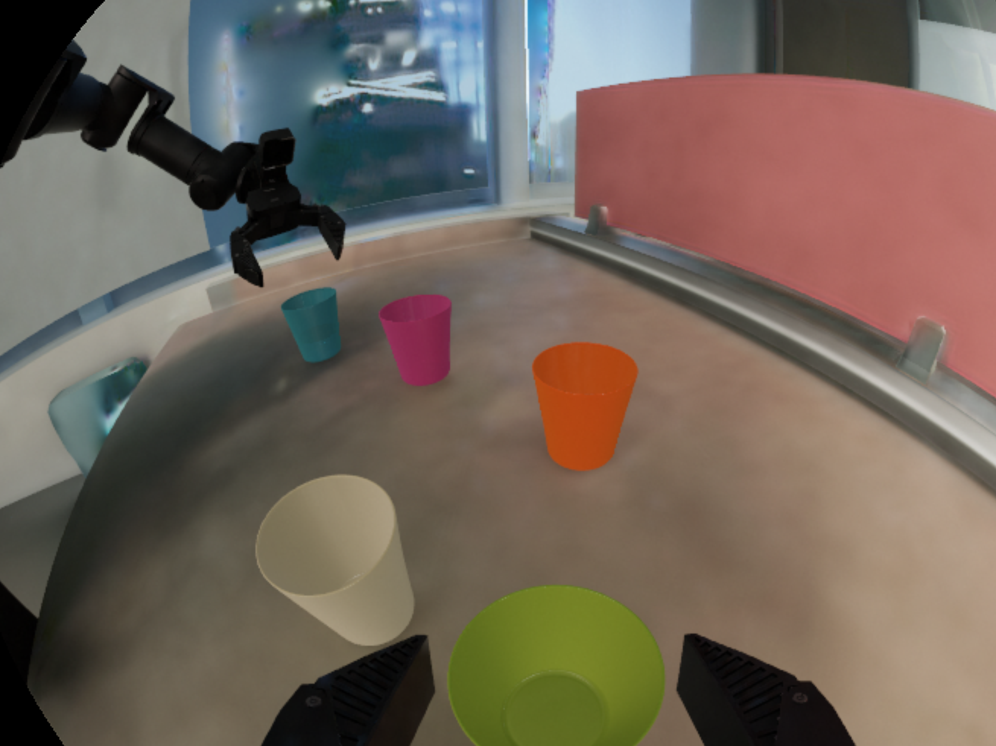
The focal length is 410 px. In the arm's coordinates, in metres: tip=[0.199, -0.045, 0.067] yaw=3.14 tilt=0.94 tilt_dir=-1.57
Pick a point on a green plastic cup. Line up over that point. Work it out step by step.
Green plastic cup: pixel (587, 654)
Spot straight below the gripper: (554, 692)
Gap right in the image ≈ 0.017 m
Gap up in the image ≈ 0.013 m
Image right, in the arm's axes = (cos(yaw), sin(yaw)) = (cos(3.14), sin(3.14)) = (-1.000, 0.002)
Image up, in the arm's axes = (-sin(yaw), cos(yaw)) = (-0.002, -1.000)
Move = gap right × image right + gap up × image up = 0.017 × (-1.000, 0.002) + 0.013 × (-0.002, -1.000) = (-0.017, -0.013) m
Goal = tip + move = (0.199, -0.045) + (-0.017, -0.013) = (0.182, -0.058) m
Distance to move = √((-0.017)² + (-0.013)²) = 0.021 m
Lined up to begin with (within 0.02 m)? 0.021 ≥ 0.02, so no
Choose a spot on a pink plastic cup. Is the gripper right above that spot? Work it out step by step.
Pink plastic cup: pixel (425, 363)
Spot straight below the gripper: (554, 692)
Gap right in the image ≈ -0.134 m
Gap up in the image ≈ 0.308 m
Image right, in the arm's axes = (cos(yaw), sin(yaw)) = (cos(3.14), sin(3.14)) = (-1.000, 0.002)
Image up, in the arm's axes = (-sin(yaw), cos(yaw)) = (-0.002, -1.000)
Move = gap right × image right + gap up × image up = -0.134 × (-1.000, 0.002) + 0.308 × (-0.002, -1.000) = (0.133, -0.308) m
Goal = tip + move = (0.199, -0.045) + (0.133, -0.308) = (0.332, -0.353) m
Distance to move = √(0.133² + (-0.308)²) = 0.335 m
Lined up (within 0.02 m)? 0.335 ≥ 0.02, so no
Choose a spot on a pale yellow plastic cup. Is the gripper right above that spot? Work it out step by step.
Pale yellow plastic cup: pixel (345, 564)
Spot straight below the gripper: (554, 692)
Gap right in the image ≈ -0.137 m
Gap up in the image ≈ 0.069 m
Image right, in the arm's axes = (cos(yaw), sin(yaw)) = (cos(3.14), sin(3.14)) = (-1.000, 0.002)
Image up, in the arm's axes = (-sin(yaw), cos(yaw)) = (-0.002, -1.000)
Move = gap right × image right + gap up × image up = -0.137 × (-1.000, 0.002) + 0.069 × (-0.002, -1.000) = (0.137, -0.069) m
Goal = tip + move = (0.199, -0.045) + (0.137, -0.069) = (0.336, -0.114) m
Distance to move = √(0.137² + (-0.069)²) = 0.153 m
Lined up (within 0.02 m)? 0.153 ≥ 0.02, so no
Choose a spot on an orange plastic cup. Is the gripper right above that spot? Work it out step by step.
Orange plastic cup: pixel (570, 407)
Spot straight below the gripper: (554, 692)
Gap right in the image ≈ 0.013 m
Gap up in the image ≈ 0.170 m
Image right, in the arm's axes = (cos(yaw), sin(yaw)) = (cos(3.14), sin(3.14)) = (-1.000, 0.002)
Image up, in the arm's axes = (-sin(yaw), cos(yaw)) = (-0.002, -1.000)
Move = gap right × image right + gap up × image up = 0.013 × (-1.000, 0.002) + 0.170 × (-0.002, -1.000) = (-0.013, -0.170) m
Goal = tip + move = (0.199, -0.045) + (-0.013, -0.170) = (0.186, -0.215) m
Distance to move = √((-0.013)² + (-0.170)²) = 0.170 m
Lined up (within 0.02 m)? 0.170 ≥ 0.02, so no
